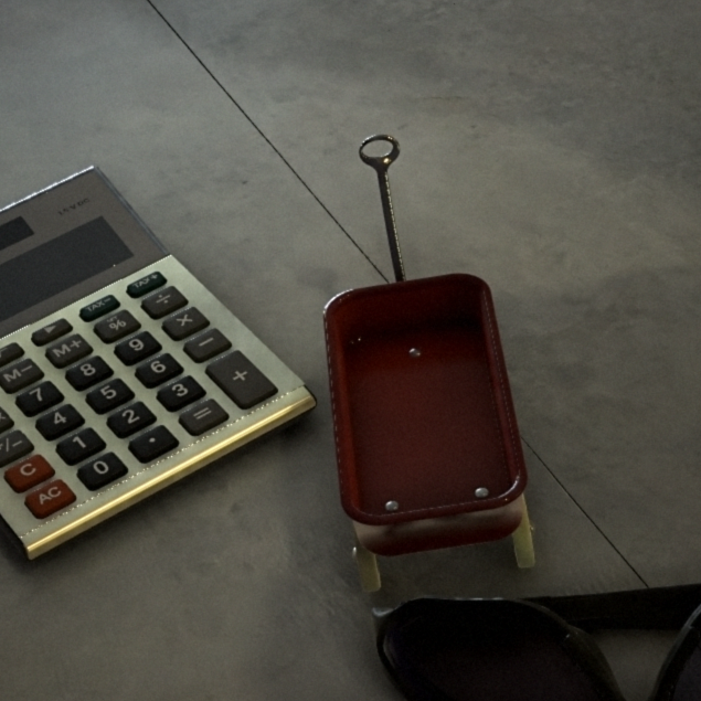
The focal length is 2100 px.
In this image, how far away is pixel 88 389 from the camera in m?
0.65

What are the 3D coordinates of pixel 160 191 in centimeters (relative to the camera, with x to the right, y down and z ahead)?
(-6.8, -5.7, 75.5)

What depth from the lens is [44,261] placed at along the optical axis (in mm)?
698

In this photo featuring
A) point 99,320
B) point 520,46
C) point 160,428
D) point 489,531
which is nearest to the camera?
point 489,531

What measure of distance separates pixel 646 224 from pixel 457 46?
13.9cm

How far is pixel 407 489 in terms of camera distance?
22.75 inches

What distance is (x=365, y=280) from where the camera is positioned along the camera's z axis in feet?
2.29

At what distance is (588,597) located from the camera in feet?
1.83

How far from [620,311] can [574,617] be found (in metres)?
0.14

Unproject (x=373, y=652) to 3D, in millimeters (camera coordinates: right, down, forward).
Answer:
(6, 82, 569)

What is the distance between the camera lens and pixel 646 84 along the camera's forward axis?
762 millimetres

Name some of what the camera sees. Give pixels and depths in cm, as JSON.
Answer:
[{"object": "grey calculator", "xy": [89, 308], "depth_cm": 68.0}, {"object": "black shades", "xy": [427, 649], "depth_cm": 53.8}, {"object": "red toy wagon", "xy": [403, 477], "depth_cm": 58.2}]

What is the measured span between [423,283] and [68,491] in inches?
4.78

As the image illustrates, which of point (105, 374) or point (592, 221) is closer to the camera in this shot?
point (105, 374)

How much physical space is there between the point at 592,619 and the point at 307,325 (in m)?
0.17

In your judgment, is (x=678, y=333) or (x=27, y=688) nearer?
(x=27, y=688)

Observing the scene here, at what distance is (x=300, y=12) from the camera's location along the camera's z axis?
837 mm

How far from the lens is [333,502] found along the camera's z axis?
0.62 metres
